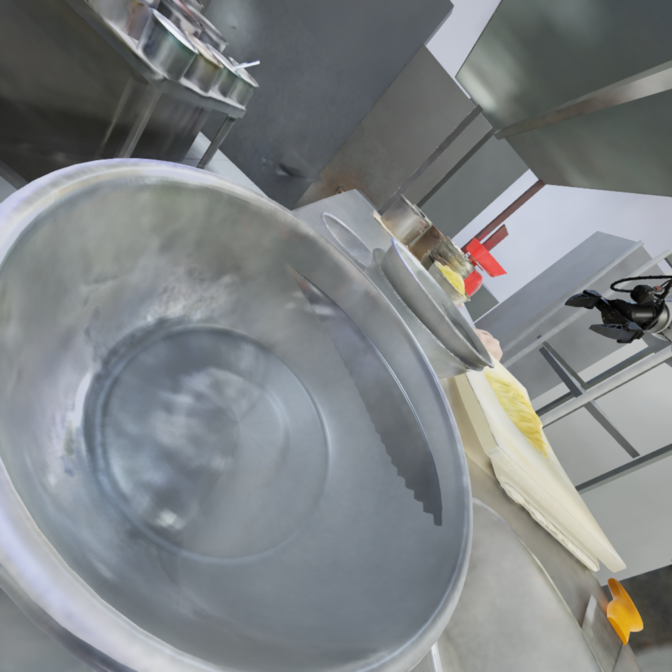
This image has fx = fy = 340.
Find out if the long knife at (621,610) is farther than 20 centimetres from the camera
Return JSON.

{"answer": true}

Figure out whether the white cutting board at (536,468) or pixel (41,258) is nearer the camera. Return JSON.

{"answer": "pixel (41,258)"}

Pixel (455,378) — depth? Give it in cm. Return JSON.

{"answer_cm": 63}

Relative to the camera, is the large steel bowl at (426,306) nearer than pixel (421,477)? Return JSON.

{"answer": false}

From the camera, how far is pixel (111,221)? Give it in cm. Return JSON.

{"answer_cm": 15}

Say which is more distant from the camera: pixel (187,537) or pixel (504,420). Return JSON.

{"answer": "pixel (504,420)"}

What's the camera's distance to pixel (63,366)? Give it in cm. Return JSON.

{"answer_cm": 14}

